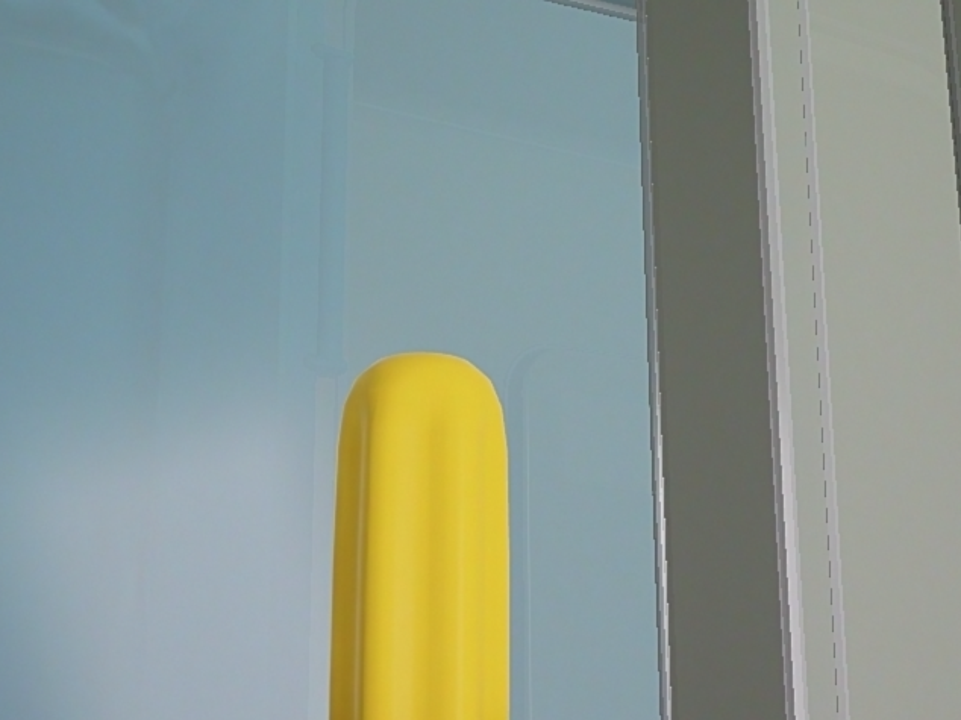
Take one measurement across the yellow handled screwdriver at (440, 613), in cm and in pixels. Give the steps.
Actual size: about 1.8 cm
Opposite edges: (330, 613), (508, 613)
Size in the image = 508 - 330 = 178 px
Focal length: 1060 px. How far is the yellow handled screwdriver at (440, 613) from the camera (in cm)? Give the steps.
Depth = focal length * actual size / size in the image = 1060 * 1.8 / 178 = 10.7 cm
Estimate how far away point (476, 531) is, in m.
0.106
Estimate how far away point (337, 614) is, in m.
0.109
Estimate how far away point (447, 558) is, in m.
0.104
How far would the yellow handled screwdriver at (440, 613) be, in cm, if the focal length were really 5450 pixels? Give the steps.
Depth = focal length * actual size / size in the image = 5450 * 1.8 / 178 = 55.1 cm
